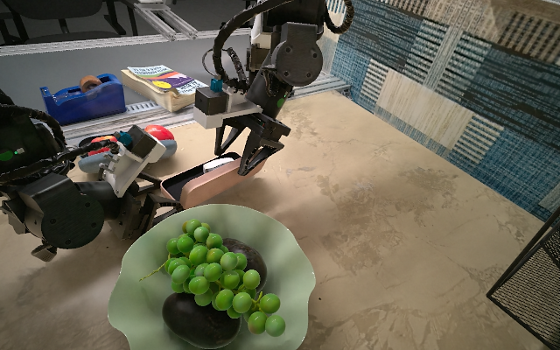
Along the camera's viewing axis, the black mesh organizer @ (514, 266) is 32.9 cm out.
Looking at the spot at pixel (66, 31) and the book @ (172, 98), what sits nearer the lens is the book @ (172, 98).
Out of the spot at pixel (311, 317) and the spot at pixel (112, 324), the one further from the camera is the spot at pixel (311, 317).
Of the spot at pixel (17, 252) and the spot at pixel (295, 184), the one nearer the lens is the spot at pixel (17, 252).
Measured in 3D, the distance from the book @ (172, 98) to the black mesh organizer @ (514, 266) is 68.4 cm.
